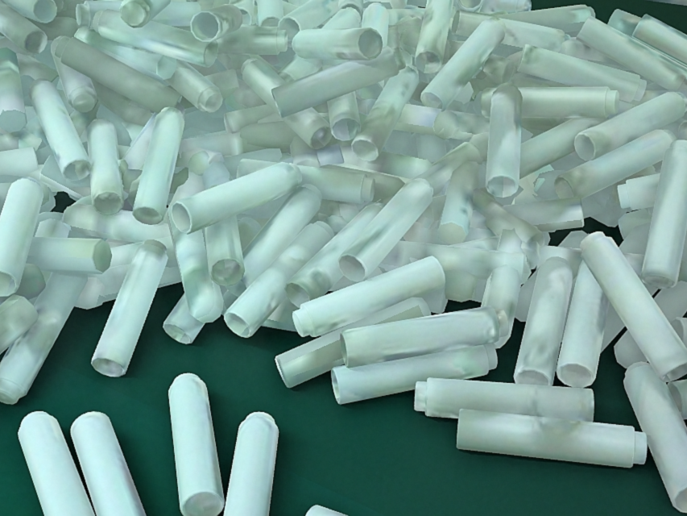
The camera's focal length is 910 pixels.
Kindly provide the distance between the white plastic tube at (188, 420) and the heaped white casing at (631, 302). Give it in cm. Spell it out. twenty-one centimetres
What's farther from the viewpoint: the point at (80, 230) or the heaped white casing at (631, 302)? the point at (80, 230)
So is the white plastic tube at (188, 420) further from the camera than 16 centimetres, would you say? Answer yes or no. yes
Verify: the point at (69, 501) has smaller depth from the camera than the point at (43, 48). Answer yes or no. yes
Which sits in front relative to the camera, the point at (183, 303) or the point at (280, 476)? the point at (280, 476)
